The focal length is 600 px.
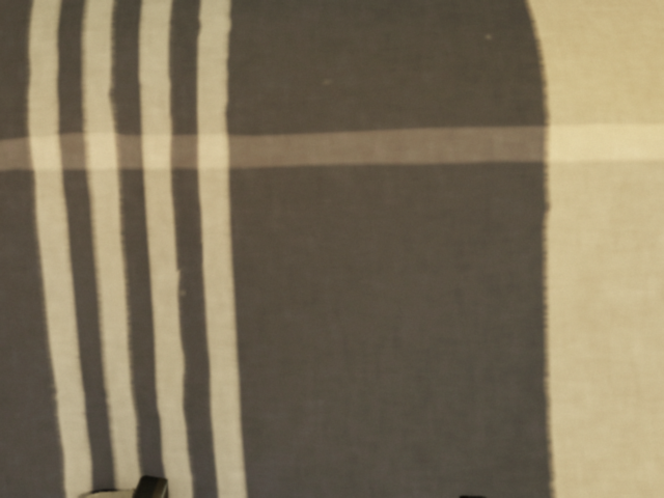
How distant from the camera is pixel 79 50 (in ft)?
0.398

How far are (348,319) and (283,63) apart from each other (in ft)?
0.171

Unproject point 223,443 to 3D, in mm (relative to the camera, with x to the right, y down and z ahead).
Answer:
(-21, 39, 119)

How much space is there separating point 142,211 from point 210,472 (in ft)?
0.177

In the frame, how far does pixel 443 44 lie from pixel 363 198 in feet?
0.115

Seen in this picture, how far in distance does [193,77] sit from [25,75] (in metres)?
0.035

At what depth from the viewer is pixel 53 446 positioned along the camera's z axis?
12.5cm

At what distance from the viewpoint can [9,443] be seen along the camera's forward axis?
0.125m

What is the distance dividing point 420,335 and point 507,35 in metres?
0.062

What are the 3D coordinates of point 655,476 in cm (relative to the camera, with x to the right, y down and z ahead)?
(6.3, 4.5, 11.8)

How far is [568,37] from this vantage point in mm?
120

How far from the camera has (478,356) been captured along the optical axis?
0.117 meters

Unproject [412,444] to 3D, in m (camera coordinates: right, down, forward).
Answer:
(0.016, 0.038, 0.117)

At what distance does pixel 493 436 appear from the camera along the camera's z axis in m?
0.118

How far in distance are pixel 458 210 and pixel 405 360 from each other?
3.1 cm

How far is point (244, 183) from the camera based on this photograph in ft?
0.385

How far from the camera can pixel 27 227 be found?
12.1 centimetres

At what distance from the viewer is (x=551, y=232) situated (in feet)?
0.378
